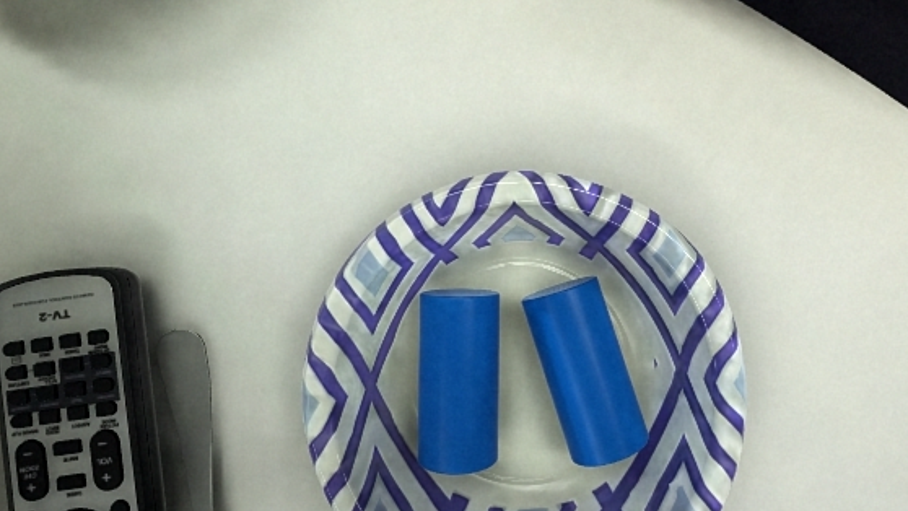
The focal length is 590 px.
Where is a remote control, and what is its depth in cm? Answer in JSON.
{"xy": [75, 436], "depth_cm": 21.4}
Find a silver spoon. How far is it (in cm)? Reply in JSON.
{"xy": [171, 352], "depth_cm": 23.3}
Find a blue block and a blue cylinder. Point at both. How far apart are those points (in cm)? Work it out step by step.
Blue block: pixel (575, 366), depth: about 20.1 cm
Blue cylinder: pixel (466, 441), depth: about 20.2 cm
Offset across the image: about 4.5 cm
Depth offset = 20.2 - 20.1 = 0.1 cm
Distance = sqrt(offset across the image^2 + depth offset^2) = sqrt(4.5^2 + 0.1^2) = 4.5 cm
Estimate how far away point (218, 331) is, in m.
0.24
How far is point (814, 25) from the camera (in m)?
0.99
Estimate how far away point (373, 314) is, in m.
0.21
